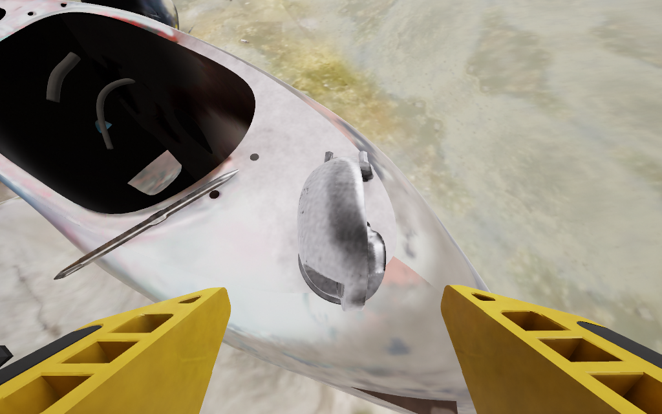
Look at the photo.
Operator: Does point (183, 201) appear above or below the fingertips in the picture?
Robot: above
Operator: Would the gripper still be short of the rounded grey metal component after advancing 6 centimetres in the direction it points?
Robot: no
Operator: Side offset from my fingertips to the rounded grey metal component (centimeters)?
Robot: 0.4 centimetres to the left
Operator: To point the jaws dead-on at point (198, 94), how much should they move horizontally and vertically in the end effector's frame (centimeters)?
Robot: 22.0 centimetres to the left, 7.4 centimetres up
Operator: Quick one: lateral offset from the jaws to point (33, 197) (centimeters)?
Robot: 24.9 centimetres to the left
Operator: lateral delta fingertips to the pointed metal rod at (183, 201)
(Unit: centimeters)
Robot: 11.9 centimetres to the left
